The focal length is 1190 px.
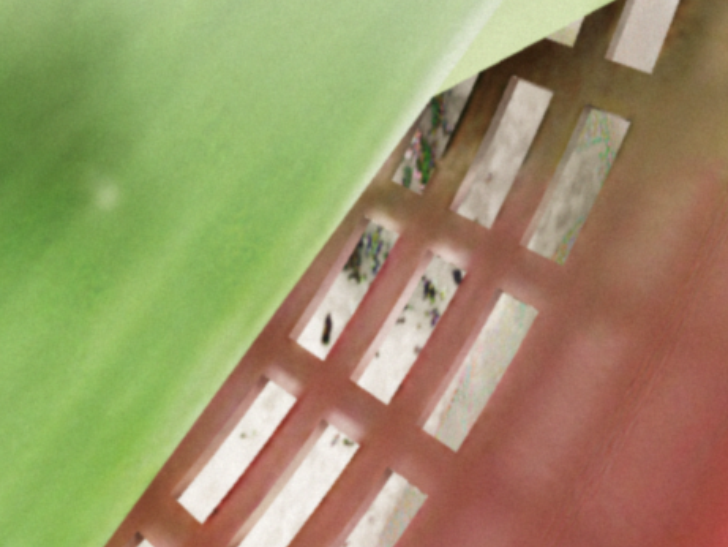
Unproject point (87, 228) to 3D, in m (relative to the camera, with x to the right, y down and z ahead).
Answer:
(-0.031, -0.005, 0.133)

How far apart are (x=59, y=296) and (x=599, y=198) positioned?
0.086 m

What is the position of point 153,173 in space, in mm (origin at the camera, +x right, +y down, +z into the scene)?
(-24, -11, 136)

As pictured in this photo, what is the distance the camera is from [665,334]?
0.563ft

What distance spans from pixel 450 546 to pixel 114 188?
0.244 ft

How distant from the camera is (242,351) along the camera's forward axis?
6.04 inches

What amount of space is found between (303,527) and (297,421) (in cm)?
1.7

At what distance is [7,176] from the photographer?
12.4 cm

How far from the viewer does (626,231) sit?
17.8cm

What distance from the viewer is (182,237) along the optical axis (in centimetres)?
14.1

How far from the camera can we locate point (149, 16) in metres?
0.128

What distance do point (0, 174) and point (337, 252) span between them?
0.083 m

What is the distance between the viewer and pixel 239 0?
0.135 metres

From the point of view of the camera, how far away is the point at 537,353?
0.587ft

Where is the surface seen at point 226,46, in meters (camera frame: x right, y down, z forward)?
(-0.016, -0.026, 0.136)

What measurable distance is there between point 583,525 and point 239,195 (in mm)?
68

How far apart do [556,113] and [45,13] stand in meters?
0.092

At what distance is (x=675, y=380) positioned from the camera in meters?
0.169
